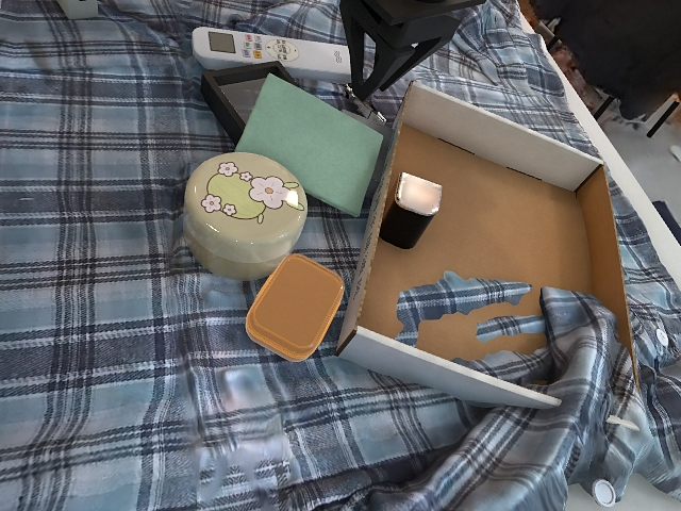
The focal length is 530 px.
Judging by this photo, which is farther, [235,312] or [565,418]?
[235,312]

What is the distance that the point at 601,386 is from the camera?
0.309 metres

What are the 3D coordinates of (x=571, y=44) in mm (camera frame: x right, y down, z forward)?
(740, -675, 1698)

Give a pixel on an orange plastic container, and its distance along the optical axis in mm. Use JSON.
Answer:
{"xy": [309, 311], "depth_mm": 316}

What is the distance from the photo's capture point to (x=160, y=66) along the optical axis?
0.423 m

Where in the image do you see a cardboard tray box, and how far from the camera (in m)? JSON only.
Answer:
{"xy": [502, 218], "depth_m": 0.440}

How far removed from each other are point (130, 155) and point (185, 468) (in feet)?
0.697

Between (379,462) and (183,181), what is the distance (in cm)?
22.2

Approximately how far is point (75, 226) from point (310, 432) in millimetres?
188

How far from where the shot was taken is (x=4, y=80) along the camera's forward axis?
0.372 m

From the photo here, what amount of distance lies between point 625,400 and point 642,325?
9.3 centimetres

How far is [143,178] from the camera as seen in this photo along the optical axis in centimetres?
35.8

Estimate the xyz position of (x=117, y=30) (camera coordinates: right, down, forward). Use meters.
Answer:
(-0.182, -0.184, 0.434)

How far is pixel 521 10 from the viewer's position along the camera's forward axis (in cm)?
211.3

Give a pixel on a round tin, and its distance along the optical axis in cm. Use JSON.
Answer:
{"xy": [212, 260], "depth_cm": 32.0}

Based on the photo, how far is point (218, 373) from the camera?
0.982ft

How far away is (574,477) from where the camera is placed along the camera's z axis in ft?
1.057

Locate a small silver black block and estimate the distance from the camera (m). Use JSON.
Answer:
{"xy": [404, 226], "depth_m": 0.367}

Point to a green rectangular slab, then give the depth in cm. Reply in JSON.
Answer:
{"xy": [324, 155], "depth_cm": 37.7}

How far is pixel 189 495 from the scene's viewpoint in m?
0.260

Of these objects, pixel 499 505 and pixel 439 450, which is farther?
pixel 439 450

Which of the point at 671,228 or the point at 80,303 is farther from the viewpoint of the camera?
the point at 671,228
